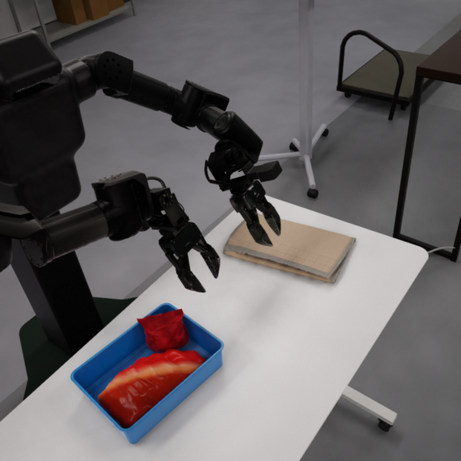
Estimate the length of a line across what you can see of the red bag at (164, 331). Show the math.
Real size ≈ 9.8 cm
Edge pixels: (145, 336), (185, 327)
Size in the image = sqrt((185 - 145)^2 + (336 - 327)^2) = 41 px
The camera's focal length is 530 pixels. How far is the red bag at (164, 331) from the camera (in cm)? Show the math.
Depth = focal length * real size / size in the image = 530 * 9.8 / 41 = 126.7 cm
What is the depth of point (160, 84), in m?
1.471
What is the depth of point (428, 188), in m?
3.020
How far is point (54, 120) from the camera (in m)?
1.230
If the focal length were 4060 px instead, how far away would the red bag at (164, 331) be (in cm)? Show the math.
Depth = focal length * real size / size in the image = 4060 * 9.8 / 41 = 970.4 cm
